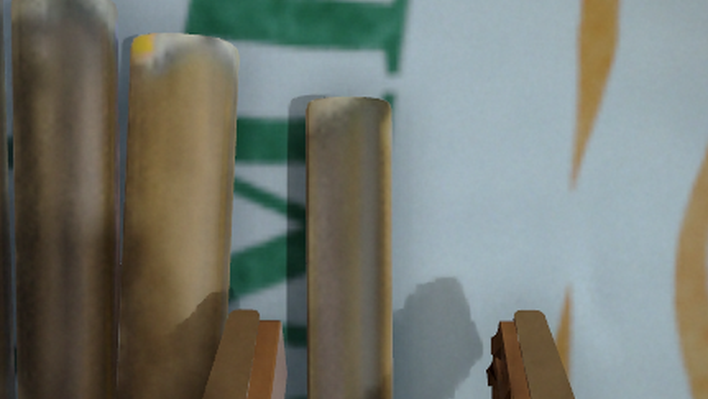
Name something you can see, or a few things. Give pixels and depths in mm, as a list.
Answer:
- rod (362, 391): 110 mm

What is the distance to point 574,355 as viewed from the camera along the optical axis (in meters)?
0.12

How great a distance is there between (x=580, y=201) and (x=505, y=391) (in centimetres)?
3.9

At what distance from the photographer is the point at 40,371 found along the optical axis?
112mm

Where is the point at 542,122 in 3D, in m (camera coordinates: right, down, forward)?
(0.031, -0.013, 0.119)

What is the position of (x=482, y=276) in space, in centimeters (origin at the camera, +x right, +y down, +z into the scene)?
(2.1, 1.3, 12.0)

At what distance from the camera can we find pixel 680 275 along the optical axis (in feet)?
0.39

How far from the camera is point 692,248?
4.68 inches

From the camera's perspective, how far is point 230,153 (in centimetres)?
11.4

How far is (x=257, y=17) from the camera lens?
119 mm

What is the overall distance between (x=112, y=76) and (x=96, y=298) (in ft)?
0.11

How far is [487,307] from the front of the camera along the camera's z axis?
120 millimetres

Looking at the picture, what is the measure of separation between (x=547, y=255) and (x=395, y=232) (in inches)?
1.01

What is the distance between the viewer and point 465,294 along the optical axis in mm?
120
